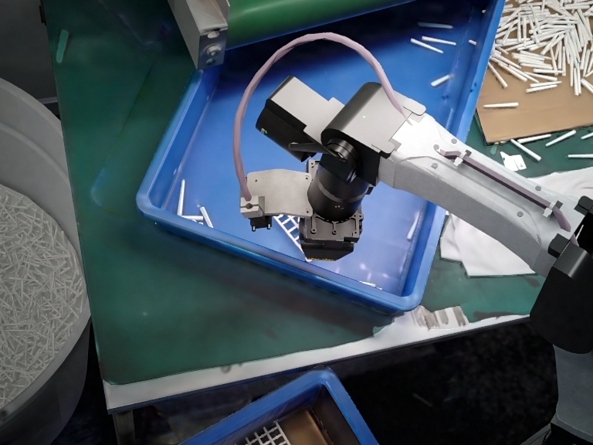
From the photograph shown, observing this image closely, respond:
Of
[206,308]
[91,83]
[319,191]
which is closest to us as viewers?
[319,191]

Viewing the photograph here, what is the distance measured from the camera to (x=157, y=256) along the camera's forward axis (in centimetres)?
119.6

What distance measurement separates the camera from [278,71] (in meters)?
1.326

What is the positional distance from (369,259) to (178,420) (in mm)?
903

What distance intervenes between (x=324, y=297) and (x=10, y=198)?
77.2 centimetres

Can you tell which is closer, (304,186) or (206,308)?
(304,186)

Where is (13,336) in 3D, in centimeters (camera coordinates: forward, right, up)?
(162.5, -48.2, -19.4)

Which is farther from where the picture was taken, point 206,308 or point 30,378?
point 30,378

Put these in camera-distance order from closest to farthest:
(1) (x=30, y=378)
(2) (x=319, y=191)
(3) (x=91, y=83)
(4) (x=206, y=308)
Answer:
(2) (x=319, y=191)
(4) (x=206, y=308)
(3) (x=91, y=83)
(1) (x=30, y=378)

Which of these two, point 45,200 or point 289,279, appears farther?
point 45,200

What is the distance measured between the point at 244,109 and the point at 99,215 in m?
0.341

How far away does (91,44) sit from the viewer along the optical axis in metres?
1.305

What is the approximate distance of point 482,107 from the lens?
4.442ft

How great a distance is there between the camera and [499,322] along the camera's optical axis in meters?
1.227

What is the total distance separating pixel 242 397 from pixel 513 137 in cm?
94.4

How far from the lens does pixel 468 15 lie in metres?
1.412

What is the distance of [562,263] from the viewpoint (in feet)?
2.519

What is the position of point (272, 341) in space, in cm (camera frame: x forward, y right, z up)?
(117.2, -3.0, -14.7)

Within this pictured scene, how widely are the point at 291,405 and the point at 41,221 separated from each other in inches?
29.75

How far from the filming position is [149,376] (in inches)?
44.55

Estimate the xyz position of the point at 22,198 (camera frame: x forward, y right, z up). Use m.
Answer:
(1.723, -0.496, 0.044)

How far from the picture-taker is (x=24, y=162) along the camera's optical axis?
163.2 centimetres

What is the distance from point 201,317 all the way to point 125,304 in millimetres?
95
